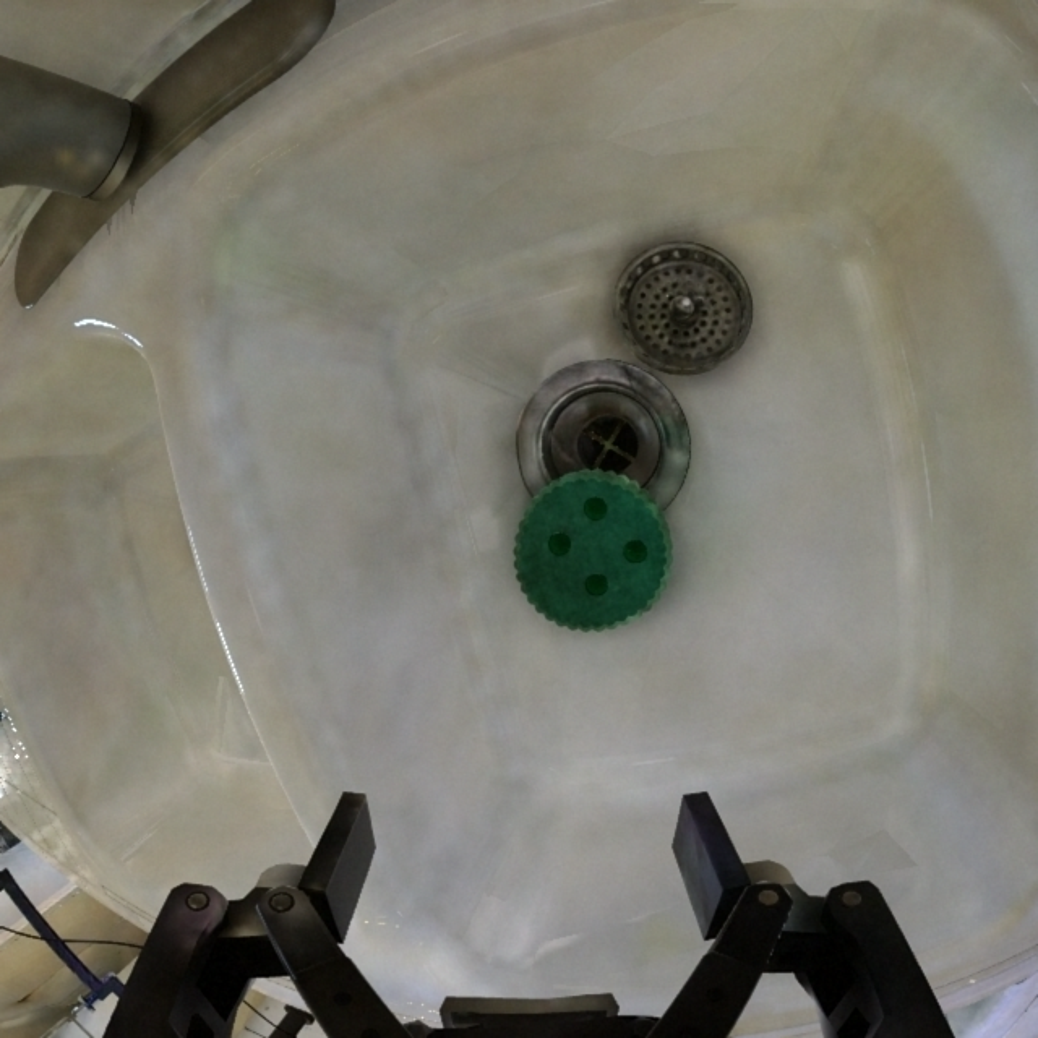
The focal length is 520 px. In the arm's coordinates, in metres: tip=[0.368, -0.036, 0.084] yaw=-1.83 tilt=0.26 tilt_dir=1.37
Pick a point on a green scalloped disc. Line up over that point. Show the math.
Green scalloped disc: at (599, 579)
Spot straight below the gripper: (596, 606)
Gap right in the image ≈ -0.003 m
Gap up in the image ≈ 0.006 m
Image right, in the arm's axes = (cos(yaw), sin(yaw)) = (cos(-1.83), sin(-1.83)) = (-0.256, -0.967)
Image up, in the arm's axes = (-sin(yaw), cos(yaw)) = (0.967, -0.256)
Move = gap right × image right + gap up × image up = -0.003 × (-0.256, -0.967) + 0.006 × (0.967, -0.256) = (0.007, 0.001) m
Goal = tip + move = (0.368, -0.036) + (0.007, 0.001) = (0.375, -0.035) m
Distance to move = √(0.007² + 0.001²) = 0.007 m
Lined up already (within 0.02 m)? 0.007 < 0.02, so yes
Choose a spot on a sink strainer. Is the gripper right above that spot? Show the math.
Sink strainer: at (680, 308)
Spot straight below the gripper: (596, 606)
Gap right in the image ≈ 0.046 m
Gap up in the image ≈ 0.178 m
Image right, in the arm's axes = (cos(yaw), sin(yaw)) = (cos(-1.83), sin(-1.83)) = (-0.256, -0.967)
Image up, in the arm's axes = (-sin(yaw), cos(yaw)) = (0.967, -0.256)
Move = gap right × image right + gap up × image up = 0.046 × (-0.256, -0.967) + 0.178 × (0.967, -0.256) = (0.160, -0.090) m
Goal = tip + move = (0.368, -0.036) + (0.160, -0.090) = (0.528, -0.126) m
Distance to move = √(0.160² + (-0.090)²) = 0.184 m
Lined up (within 0.02 m)? 0.184 ≥ 0.02, so no
